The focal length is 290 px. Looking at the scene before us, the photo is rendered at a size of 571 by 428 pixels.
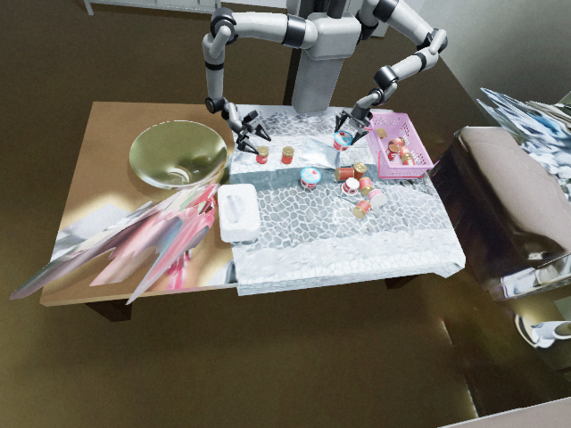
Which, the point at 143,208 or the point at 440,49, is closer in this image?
the point at 143,208

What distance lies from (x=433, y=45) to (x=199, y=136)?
3.017ft

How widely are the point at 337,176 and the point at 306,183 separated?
0.488 feet

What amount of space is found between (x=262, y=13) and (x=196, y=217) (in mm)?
671

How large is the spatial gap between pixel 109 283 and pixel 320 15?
3.750ft

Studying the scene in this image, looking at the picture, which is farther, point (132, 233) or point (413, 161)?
point (413, 161)

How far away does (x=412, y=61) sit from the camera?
3.277ft

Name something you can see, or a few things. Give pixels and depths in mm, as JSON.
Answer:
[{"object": "blue lidded red cup", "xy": [339, 140], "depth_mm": 1146}, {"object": "white tissue box", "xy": [246, 222], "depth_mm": 944}, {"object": "silver foil pouch", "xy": [318, 154], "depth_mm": 1245}, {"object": "olive-green bowl", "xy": [194, 155], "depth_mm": 1168}, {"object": "pink plastic basket", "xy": [383, 171], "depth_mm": 1252}]

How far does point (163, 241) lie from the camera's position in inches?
33.95

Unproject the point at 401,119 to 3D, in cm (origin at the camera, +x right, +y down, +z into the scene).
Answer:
(55.1, -45.3, 140.1)

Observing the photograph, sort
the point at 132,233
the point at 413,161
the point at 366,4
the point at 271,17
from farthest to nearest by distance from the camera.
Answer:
the point at 413,161
the point at 366,4
the point at 271,17
the point at 132,233

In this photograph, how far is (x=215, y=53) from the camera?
3.148 feet

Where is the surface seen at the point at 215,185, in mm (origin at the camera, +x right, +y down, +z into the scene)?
(-252, -101, 1059)

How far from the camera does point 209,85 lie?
3.522 feet

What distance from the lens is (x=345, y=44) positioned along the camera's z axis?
3.655ft

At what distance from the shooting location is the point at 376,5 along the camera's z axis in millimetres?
1040

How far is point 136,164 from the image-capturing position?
1.044m

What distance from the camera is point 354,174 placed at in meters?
1.211
